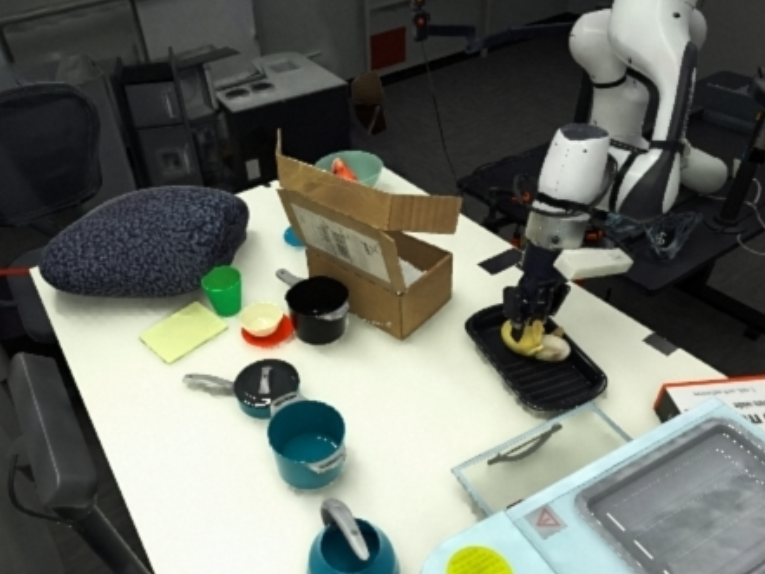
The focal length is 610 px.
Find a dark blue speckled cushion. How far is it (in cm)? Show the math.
Location: (156, 228)
Edges: (50, 241), (244, 241)
Apparent size = 244 - 50 = 194 px
Real size ≈ 38.9 cm
Depth = focal length * real size / apparent size = 610 * 38.9 / 194 = 122.3 cm
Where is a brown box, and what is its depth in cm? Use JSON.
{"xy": [368, 247], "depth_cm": 98.9}
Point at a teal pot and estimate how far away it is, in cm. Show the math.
Location: (309, 465)
Edges: (304, 397), (309, 490)
Apparent size = sqrt((309 - 304)^2 + (490 - 397)^2) = 93 px
Real size ≈ 13.5 cm
Depth = focal length * real size / apparent size = 610 * 13.5 / 93 = 88.5 cm
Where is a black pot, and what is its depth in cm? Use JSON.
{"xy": [325, 293], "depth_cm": 117.3}
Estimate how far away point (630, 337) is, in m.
1.082
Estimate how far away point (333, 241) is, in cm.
106.5
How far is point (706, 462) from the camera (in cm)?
65.4
